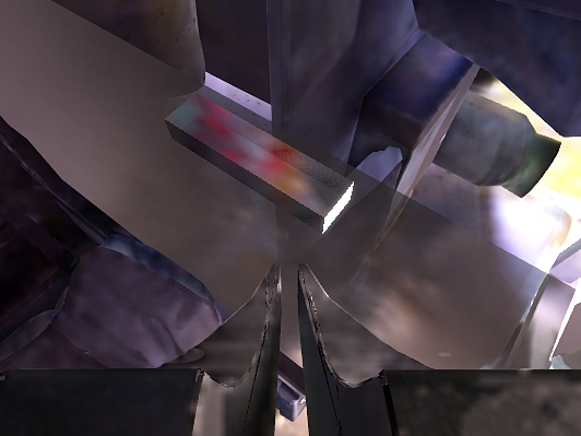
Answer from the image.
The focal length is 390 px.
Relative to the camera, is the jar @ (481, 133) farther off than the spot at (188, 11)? no
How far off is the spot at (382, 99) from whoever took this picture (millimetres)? Estimated at 277 millimetres.
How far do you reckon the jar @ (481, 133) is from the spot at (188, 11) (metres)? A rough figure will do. I'd say 0.39 metres.
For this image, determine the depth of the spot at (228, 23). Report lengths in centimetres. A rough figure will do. It's about 78 centimetres away.
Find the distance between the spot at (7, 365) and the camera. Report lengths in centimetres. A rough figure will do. It's roughly 65 centimetres from the lens.
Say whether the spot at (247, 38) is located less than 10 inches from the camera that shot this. no
